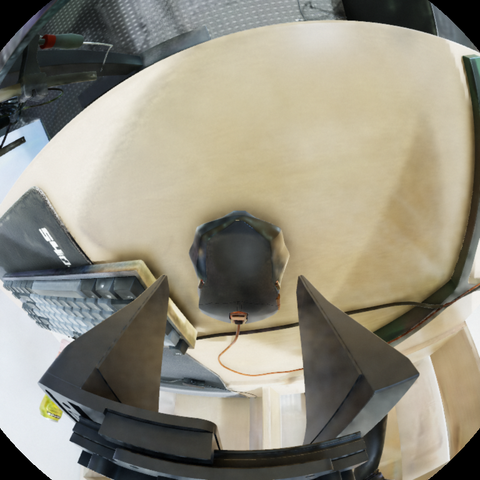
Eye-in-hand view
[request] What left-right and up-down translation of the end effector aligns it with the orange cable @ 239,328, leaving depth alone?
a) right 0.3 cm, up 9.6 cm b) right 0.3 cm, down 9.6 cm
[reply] b
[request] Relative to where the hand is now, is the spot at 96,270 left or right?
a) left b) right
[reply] a
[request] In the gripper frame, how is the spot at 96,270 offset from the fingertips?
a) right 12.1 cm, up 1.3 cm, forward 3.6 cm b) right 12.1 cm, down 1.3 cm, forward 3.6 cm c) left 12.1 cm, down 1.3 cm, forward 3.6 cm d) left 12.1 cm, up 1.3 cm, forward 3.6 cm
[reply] c
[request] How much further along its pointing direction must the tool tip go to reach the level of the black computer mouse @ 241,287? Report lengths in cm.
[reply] 0.7 cm
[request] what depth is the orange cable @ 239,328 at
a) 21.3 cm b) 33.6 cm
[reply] a
